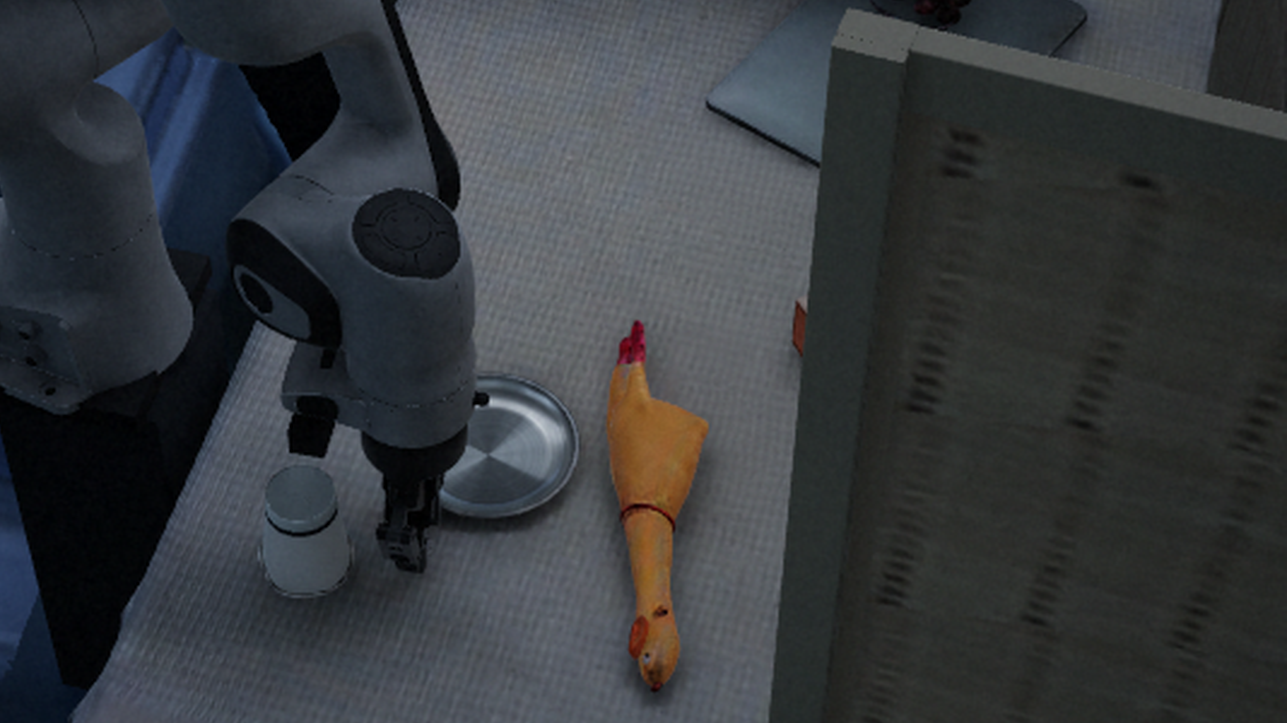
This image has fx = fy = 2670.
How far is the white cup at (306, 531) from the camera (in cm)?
204.3
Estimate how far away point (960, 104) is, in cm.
100.2
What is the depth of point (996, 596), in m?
1.241
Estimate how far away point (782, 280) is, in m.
2.154
